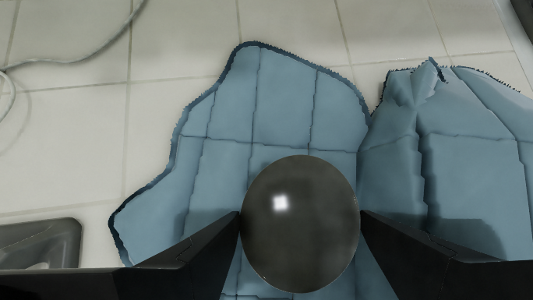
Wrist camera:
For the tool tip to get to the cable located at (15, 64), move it 10.0 inches to the left, 4.2 inches up and 4.0 inches forward.
